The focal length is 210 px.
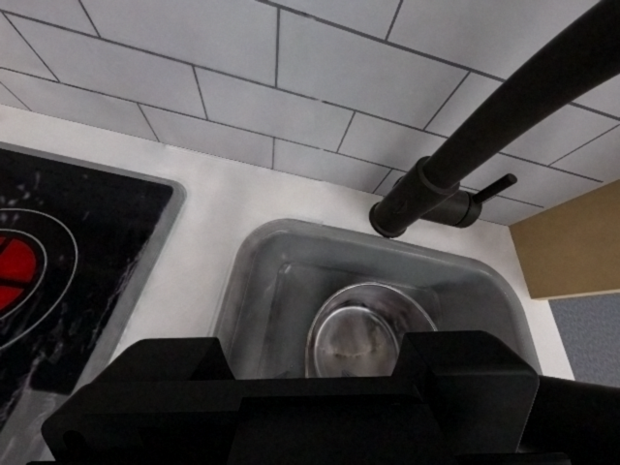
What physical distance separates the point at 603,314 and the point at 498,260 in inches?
59.69

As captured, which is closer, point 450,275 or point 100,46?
point 100,46

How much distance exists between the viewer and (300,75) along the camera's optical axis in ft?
0.401

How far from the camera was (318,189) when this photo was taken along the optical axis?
197 mm

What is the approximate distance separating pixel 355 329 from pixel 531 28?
228mm

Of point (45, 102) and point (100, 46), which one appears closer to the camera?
point (100, 46)

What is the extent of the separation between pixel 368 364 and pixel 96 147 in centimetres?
30.1

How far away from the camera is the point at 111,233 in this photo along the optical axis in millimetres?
143

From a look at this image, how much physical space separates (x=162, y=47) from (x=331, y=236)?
15.7 centimetres

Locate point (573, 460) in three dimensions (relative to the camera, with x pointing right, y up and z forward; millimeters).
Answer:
(65, -56, 52)

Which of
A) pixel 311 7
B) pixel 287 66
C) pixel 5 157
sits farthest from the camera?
pixel 5 157

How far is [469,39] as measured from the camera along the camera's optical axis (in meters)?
0.099

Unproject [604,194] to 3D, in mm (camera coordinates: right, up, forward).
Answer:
(223, 29, 161)

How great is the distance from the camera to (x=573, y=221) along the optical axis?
176mm

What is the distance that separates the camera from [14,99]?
0.165 meters

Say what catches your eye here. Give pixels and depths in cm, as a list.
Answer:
- tap lever (503, 185): 13.7 cm

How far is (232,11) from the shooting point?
10.1 centimetres

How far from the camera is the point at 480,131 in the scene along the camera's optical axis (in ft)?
0.335
